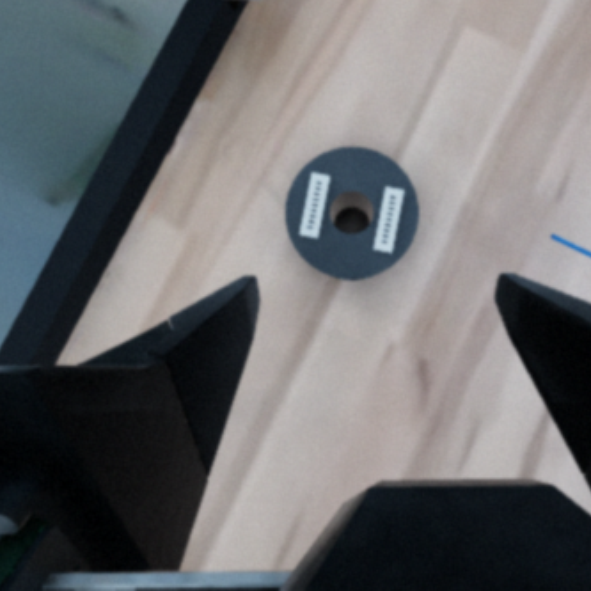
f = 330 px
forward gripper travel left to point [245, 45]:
6.5 inches.
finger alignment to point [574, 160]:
Right 5.3 inches and up 1.0 inches.
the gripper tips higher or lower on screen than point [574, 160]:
Lower.
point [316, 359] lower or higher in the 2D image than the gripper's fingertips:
Lower.
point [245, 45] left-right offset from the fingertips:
Left 3.1 inches.
